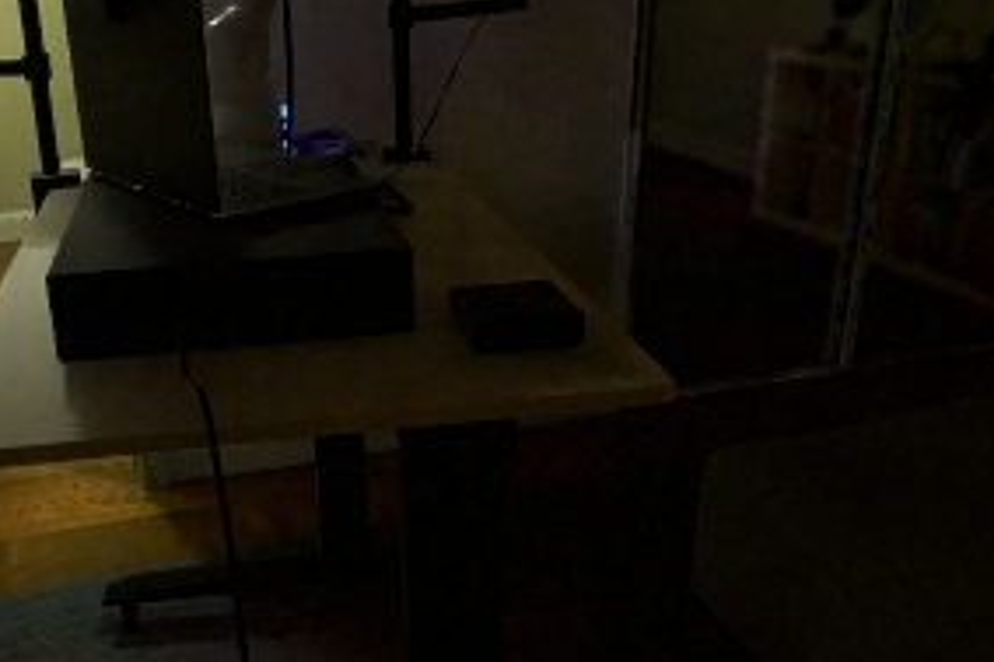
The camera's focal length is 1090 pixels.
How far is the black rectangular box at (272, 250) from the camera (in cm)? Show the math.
Real size ≈ 35.0 cm
Opposite edges: (49, 270), (405, 239)
Size in pixels = √((405 - 49)² + (270 - 239)²) = 357 px
Depth = focal length · real size / size in pixels = 1090 · 35.0 / 357 = 106.9 cm
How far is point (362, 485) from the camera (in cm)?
222.0
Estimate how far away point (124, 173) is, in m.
1.30
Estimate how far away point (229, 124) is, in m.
1.79
